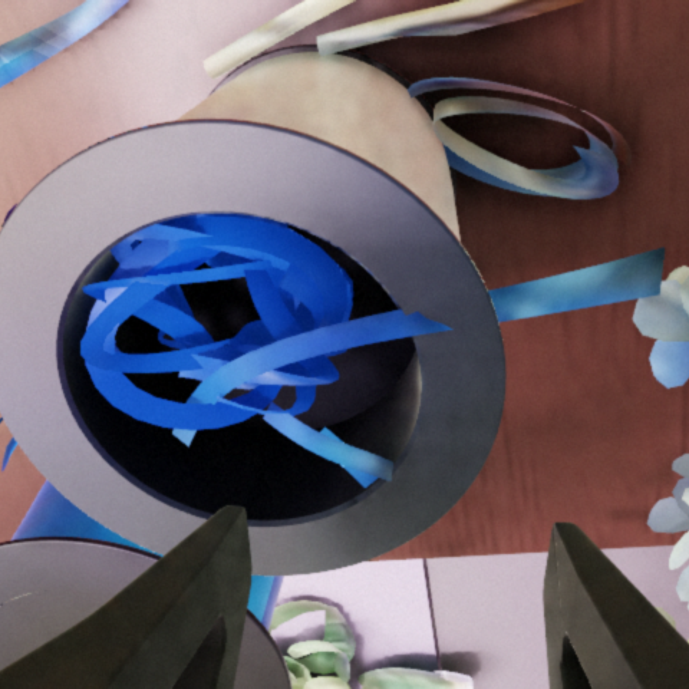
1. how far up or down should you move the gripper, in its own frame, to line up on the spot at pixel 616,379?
5.0 cm down
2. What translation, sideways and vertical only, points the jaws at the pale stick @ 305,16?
2.9 cm left, 5.7 cm up
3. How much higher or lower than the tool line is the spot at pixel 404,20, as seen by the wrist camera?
5.6 cm up
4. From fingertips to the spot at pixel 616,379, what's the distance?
15.2 cm
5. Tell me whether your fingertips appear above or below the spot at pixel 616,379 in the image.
below
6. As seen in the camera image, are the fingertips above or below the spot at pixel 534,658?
above
